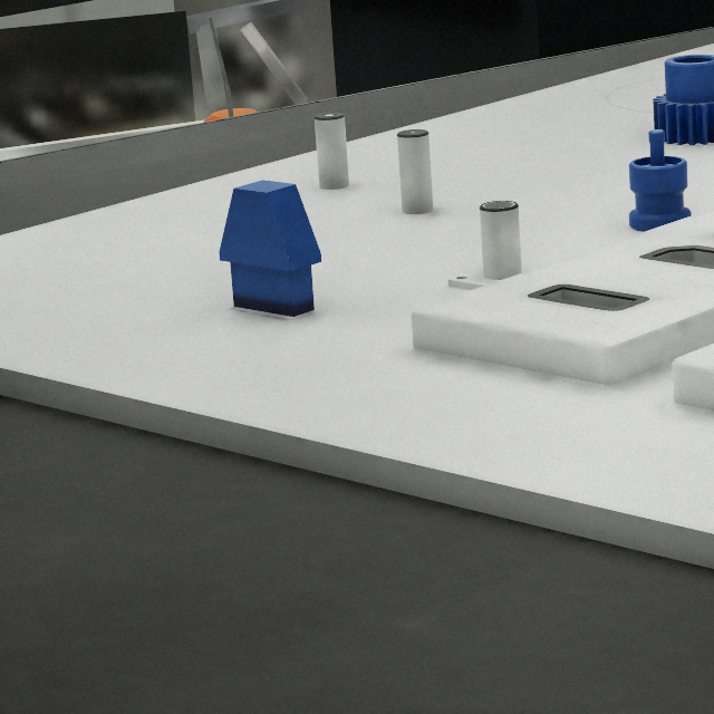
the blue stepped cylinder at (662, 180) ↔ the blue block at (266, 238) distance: 10.1cm.
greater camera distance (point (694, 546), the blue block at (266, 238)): The blue block at (266, 238).
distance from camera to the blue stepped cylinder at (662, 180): 60.6cm.
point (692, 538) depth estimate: 42.1cm.
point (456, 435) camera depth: 47.5cm.
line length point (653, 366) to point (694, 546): 8.5cm.
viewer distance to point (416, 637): 40.1cm.
